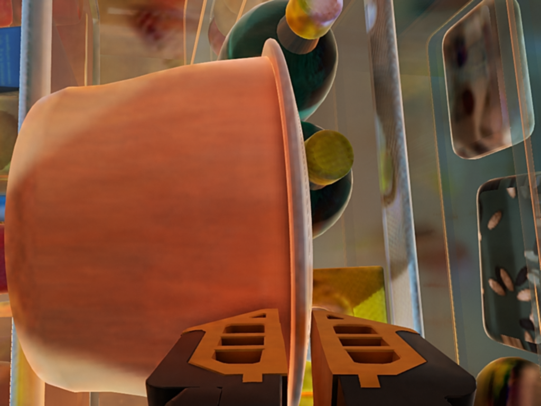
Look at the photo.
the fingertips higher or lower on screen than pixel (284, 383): Higher
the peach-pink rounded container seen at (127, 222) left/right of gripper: Left
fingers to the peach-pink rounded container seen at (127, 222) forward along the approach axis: 0.015 metres
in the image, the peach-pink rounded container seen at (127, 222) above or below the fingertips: Above
